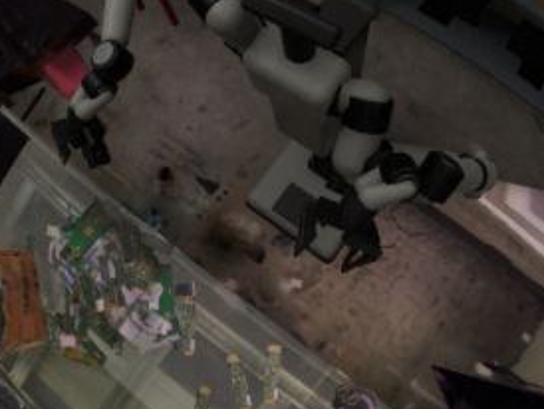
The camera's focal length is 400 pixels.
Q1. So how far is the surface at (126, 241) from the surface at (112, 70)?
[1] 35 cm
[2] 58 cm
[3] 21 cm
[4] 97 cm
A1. [2]

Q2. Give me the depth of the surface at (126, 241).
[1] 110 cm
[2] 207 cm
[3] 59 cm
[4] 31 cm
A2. [1]

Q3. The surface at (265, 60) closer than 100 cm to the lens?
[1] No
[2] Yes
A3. [2]

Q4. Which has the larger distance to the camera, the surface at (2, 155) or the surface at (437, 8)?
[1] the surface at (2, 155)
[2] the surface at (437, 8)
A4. [2]

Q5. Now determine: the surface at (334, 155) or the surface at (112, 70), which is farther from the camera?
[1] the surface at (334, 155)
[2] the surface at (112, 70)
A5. [1]

